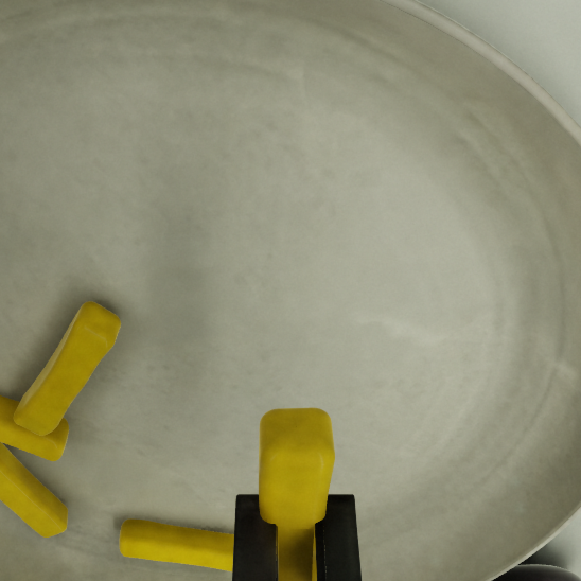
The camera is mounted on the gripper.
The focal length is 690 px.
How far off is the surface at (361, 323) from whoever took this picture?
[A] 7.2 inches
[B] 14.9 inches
[A] 7.2 inches
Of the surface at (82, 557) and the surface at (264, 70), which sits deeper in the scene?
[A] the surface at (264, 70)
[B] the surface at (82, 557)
[B] the surface at (82, 557)
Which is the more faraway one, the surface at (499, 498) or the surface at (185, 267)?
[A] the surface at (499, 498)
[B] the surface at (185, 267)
[A] the surface at (499, 498)
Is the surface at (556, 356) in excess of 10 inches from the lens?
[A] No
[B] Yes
[A] No
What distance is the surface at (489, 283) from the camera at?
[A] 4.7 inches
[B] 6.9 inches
[B] 6.9 inches
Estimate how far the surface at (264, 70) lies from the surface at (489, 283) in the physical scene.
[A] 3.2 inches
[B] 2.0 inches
[A] 3.2 inches
